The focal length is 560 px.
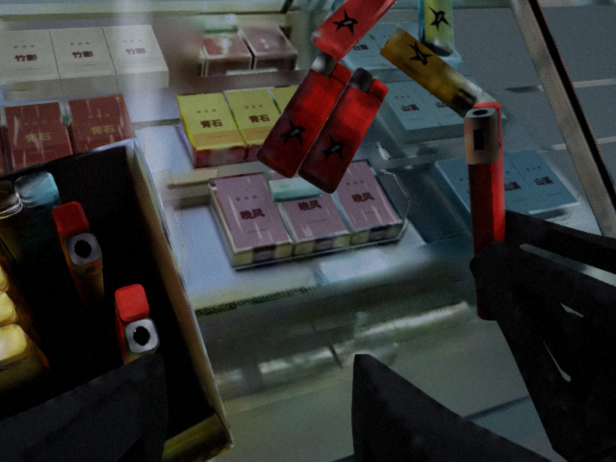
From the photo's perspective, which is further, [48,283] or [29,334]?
[48,283]

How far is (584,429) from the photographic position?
193 mm

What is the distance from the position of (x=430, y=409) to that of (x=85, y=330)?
0.21m

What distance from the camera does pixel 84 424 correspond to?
0.06m

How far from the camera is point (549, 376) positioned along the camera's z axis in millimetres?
198

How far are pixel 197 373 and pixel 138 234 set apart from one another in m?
0.07

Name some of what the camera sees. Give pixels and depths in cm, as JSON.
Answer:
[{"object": "red lighter", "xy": [484, 137], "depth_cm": 18.2}]

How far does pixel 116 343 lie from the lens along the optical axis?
9.46 inches

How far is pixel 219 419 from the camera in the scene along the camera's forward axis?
241mm

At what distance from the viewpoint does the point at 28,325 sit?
0.20 m

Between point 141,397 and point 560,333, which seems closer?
point 141,397

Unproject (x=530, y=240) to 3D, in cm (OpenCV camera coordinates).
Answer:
(8.6, 0.4, 21.6)

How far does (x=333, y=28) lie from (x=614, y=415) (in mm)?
248

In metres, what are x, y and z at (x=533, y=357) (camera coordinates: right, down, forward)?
(0.080, 0.045, 0.200)

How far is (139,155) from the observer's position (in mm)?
197

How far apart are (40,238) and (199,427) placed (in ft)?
0.34

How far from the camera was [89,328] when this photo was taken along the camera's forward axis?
238 mm

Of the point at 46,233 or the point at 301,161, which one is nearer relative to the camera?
the point at 46,233
